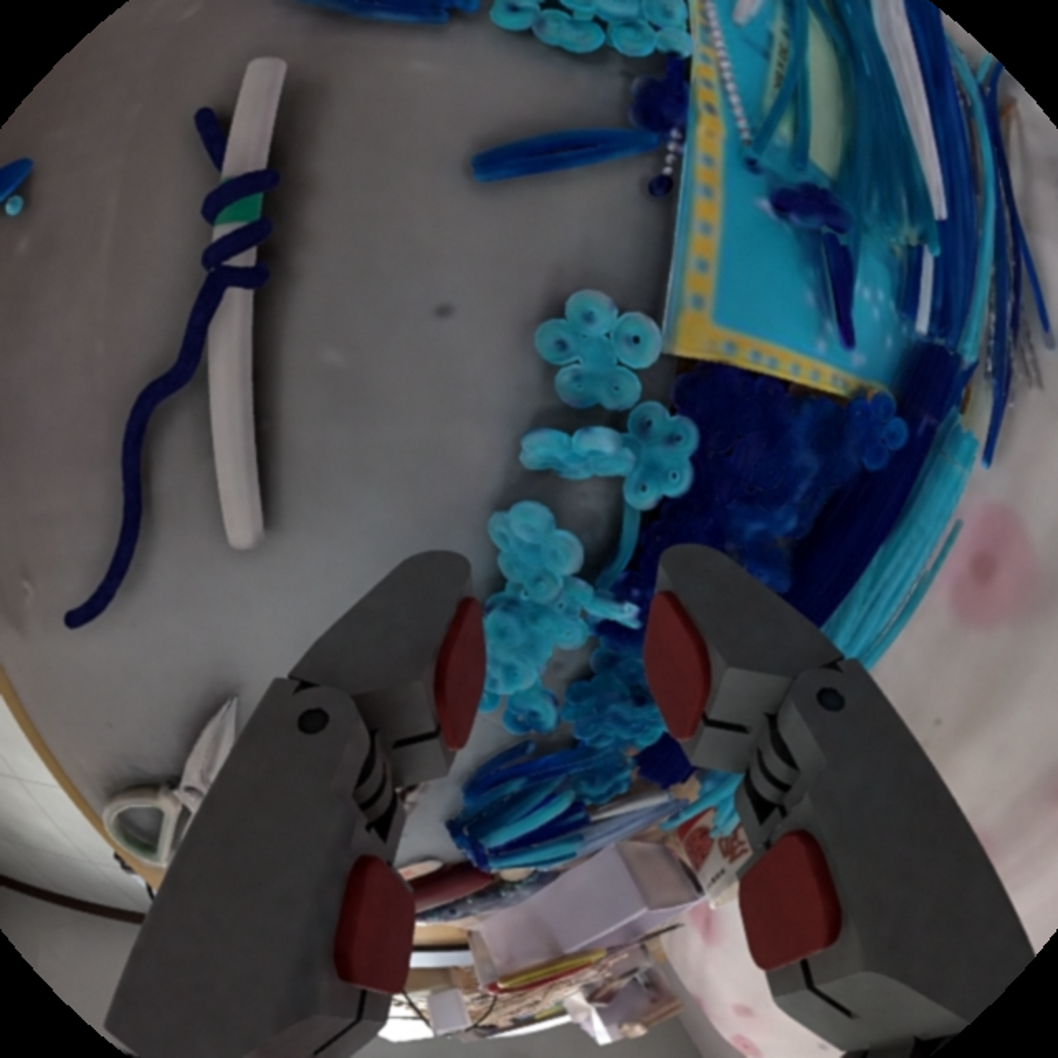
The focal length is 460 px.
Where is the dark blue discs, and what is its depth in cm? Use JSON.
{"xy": [779, 473], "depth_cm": 16.0}
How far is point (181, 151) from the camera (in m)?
0.072
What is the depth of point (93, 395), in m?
0.091
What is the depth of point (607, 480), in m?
0.165
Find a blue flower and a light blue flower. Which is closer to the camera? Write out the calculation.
Blue flower: at (526, 701), depth ≈ 17.1 cm
Light blue flower: at (533, 536), depth ≈ 14.3 cm
Comparison: 14.3 < 17.1
Closer: light blue flower
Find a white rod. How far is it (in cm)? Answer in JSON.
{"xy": [233, 354], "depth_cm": 9.4}
